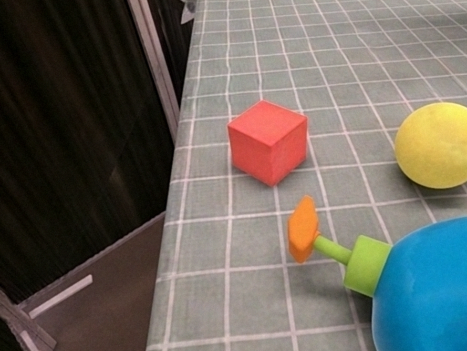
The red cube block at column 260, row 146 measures 2.9 in across.
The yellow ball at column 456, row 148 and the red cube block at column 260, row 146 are 5.5 in apart.
